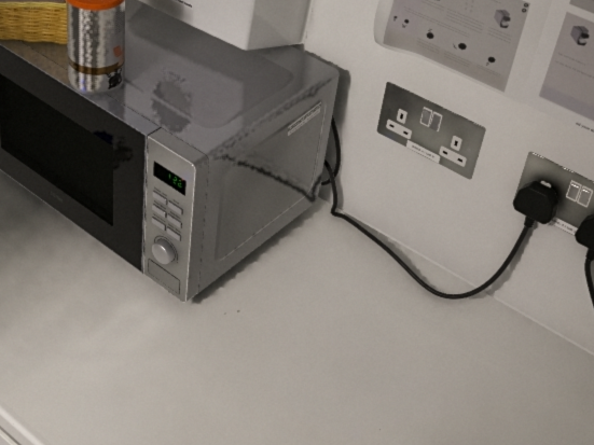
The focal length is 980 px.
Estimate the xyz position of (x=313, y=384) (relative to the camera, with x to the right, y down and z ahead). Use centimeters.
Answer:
(1.8, 19.8, 124.1)

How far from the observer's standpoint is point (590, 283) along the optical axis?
49.31 inches

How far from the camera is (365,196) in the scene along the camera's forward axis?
1440mm

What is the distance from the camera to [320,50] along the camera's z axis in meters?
1.348

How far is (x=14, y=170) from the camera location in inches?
55.25

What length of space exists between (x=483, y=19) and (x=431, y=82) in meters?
0.121

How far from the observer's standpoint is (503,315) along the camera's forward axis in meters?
1.367

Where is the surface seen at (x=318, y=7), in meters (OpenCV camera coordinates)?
(0.029, -0.290, 1.311)

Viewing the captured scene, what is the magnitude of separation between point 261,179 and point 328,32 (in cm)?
22.6

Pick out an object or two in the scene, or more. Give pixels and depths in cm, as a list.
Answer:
- silver canister [85, 59]: 116.3 cm

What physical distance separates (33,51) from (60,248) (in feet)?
0.921

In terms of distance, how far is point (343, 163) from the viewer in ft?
4.703

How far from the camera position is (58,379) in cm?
119.5

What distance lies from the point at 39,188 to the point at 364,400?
54.2 cm

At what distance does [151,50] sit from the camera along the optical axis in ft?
4.227
